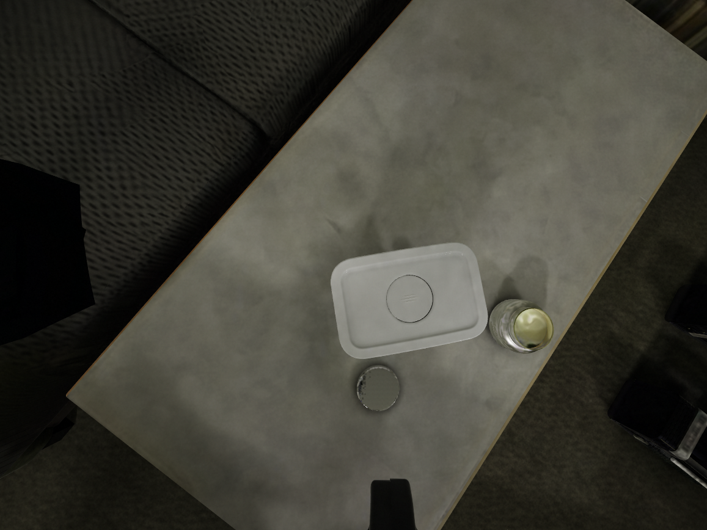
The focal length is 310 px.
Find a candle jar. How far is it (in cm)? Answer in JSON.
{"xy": [509, 329], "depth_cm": 44.1}
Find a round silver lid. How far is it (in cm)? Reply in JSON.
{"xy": [374, 397], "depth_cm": 45.3}
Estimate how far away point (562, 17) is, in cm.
56.4
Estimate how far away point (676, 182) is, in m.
1.040
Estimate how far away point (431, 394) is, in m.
0.472
